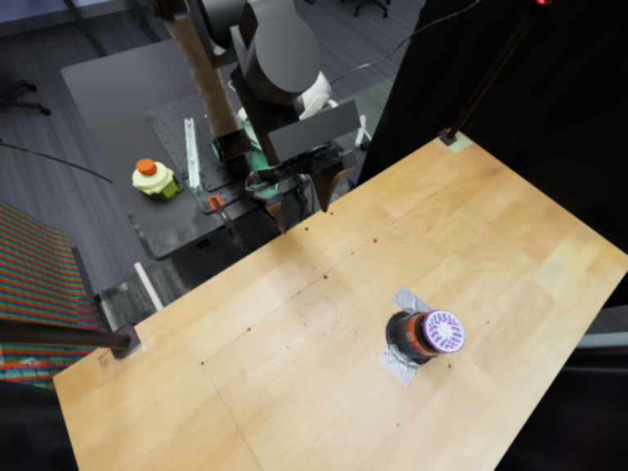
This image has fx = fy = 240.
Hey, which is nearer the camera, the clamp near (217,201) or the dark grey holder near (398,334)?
dark grey holder
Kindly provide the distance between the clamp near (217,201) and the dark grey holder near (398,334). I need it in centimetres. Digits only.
51.6
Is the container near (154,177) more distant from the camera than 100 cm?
No
